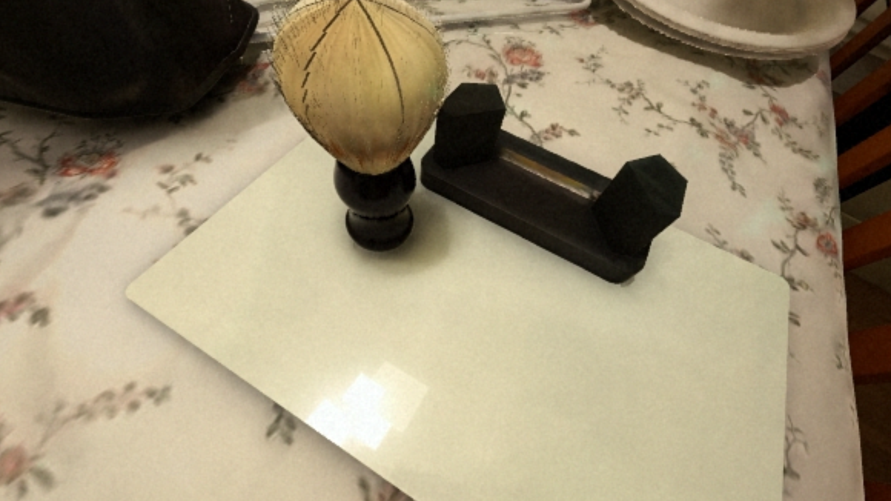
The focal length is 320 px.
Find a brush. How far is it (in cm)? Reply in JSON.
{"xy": [377, 51], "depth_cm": 8.6}
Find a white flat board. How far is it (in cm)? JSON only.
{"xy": [530, 337], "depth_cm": 16.1}
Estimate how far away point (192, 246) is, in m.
0.17
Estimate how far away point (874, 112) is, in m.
0.36
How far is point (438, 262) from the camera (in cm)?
17.6
